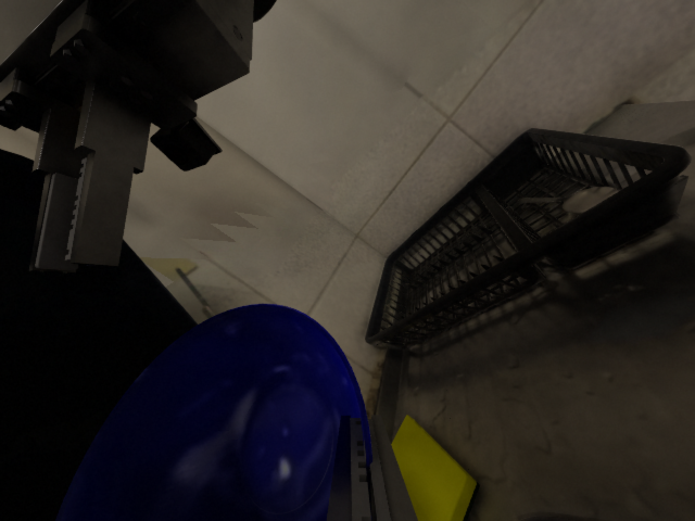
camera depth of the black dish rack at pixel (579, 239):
21.7 centimeters
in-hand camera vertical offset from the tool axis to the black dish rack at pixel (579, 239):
10.6 centimeters up
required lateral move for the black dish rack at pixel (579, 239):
Right
